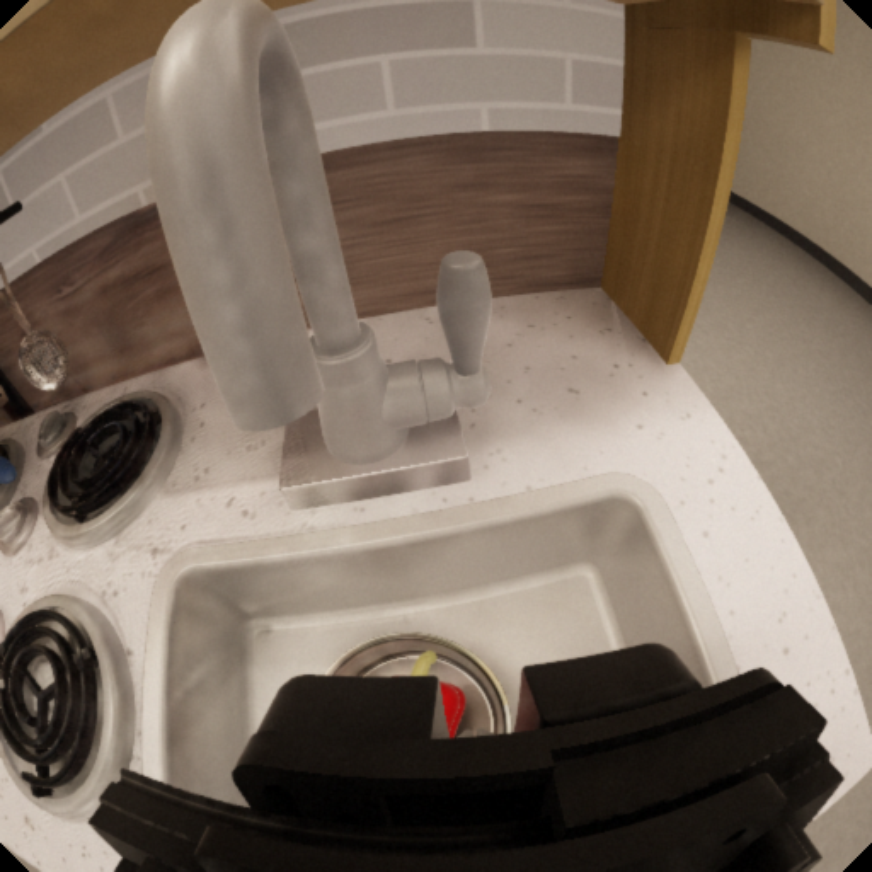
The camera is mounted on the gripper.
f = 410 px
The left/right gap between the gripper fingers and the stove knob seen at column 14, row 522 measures 329 millimetres to the left.
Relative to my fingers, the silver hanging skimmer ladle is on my left.
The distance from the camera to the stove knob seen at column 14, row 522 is 185 millimetres.
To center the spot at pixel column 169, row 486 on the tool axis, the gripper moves 178 millimetres to the left and 68 millimetres up.
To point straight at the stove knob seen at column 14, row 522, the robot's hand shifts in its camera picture up.
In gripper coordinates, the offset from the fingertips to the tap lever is 5 millimetres to the left, 165 millimetres up and 39 millimetres forward.
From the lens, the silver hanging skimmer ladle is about 207 millimetres away.
